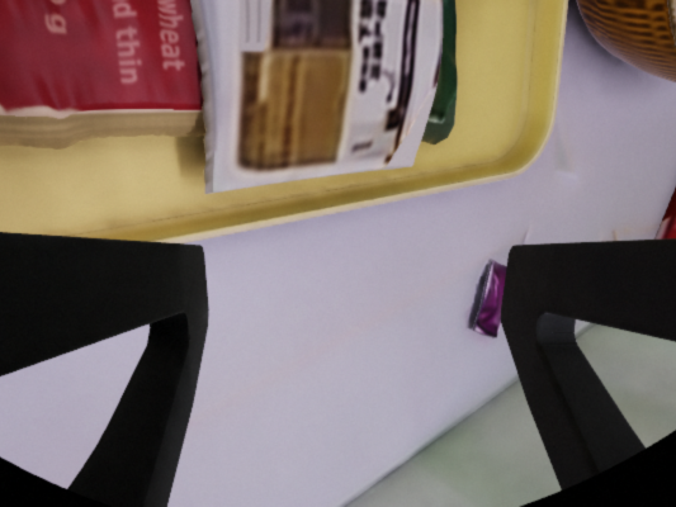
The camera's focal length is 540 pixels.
<question>the point at (622, 202) vs the point at (580, 439), which is further away</question>
<answer>point at (622, 202)</answer>
<question>What is the distance between the camera and the point at (478, 337)? Measure in millimeters.</question>
<answer>437</answer>
<question>Which object has the greater depth, the point at (521, 423) or the point at (287, 218)?</question>
<answer>point at (521, 423)</answer>
<question>I'm trying to figure out if the point at (261, 250) or the point at (572, 88) is closer to the camera. Which?</question>
<answer>point at (261, 250)</answer>
